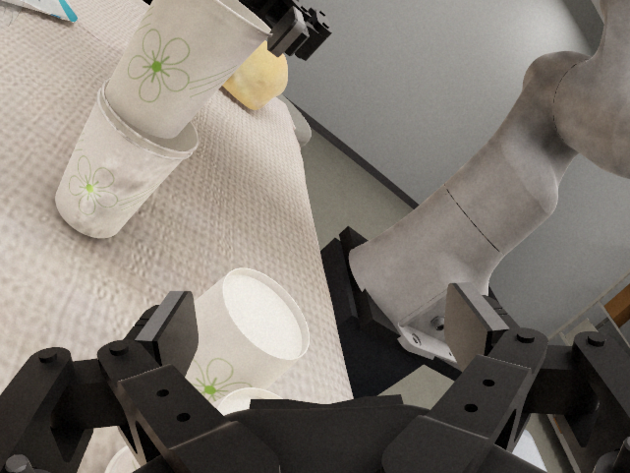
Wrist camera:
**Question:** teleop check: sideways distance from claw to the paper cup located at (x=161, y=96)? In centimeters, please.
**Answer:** left: 8.1 centimeters

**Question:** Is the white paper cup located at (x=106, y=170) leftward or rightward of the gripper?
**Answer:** left

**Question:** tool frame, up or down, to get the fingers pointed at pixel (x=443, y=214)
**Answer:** down

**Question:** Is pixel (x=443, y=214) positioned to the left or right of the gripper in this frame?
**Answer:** right

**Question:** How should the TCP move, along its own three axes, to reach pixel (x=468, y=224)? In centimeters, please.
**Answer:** right: 16.0 centimeters, down: 4.7 centimeters, forward: 28.9 centimeters

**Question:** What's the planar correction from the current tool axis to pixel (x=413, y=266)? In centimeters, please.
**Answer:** right: 10.7 centimeters, down: 9.8 centimeters

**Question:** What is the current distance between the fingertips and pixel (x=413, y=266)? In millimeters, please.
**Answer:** about 334 millimeters

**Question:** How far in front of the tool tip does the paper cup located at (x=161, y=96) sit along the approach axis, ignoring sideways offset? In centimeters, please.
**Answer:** about 8.7 centimeters

